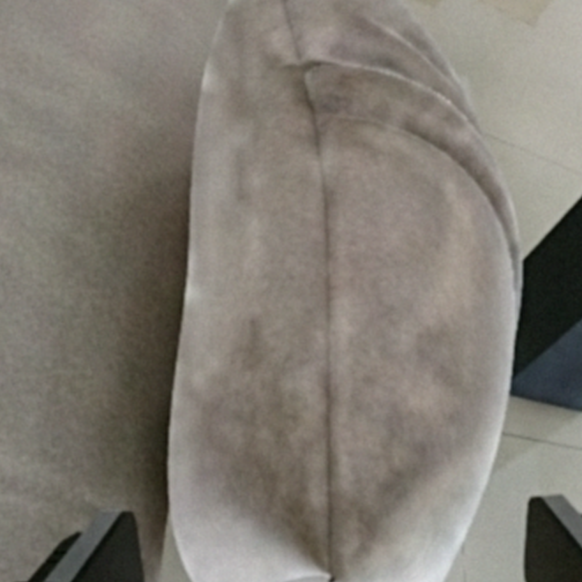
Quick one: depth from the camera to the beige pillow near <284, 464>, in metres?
About 0.112 m from the camera.
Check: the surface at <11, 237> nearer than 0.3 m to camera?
yes
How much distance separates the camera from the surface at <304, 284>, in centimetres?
That's 13.5 cm.
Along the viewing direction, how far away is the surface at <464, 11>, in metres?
That's 1.429 m.
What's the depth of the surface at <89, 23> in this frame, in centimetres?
Maybe 32.6 cm.
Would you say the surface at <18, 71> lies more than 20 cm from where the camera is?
yes
